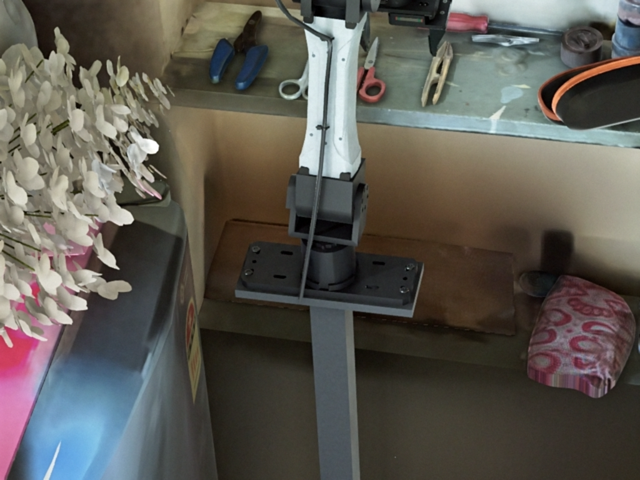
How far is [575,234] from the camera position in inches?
129.44

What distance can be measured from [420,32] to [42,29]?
49.5cm

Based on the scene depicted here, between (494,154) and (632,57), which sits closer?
(632,57)

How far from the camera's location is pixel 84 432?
8.771 feet

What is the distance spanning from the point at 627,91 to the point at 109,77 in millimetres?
680

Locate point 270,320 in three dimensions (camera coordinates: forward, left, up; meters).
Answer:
(3.337, 0.071, -0.116)

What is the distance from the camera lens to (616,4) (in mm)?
3010

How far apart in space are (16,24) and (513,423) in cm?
94.9

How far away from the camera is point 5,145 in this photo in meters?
2.67

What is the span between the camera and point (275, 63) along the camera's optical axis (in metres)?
3.05

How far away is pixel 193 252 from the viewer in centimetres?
328.8

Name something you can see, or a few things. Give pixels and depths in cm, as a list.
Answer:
- scissors (302, 84): 300.5 cm
- red handled screwdriver (461, 24): 305.7 cm
- blue handled pliers (244, 40): 306.7 cm
- round brown cap (576, 54): 299.2 cm

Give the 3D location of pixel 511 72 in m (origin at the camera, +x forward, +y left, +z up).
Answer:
(3.012, -0.247, 0.216)

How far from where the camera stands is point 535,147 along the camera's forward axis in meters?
3.20

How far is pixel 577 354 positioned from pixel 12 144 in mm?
885

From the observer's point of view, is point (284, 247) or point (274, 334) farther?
point (274, 334)

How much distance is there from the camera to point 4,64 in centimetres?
276.1
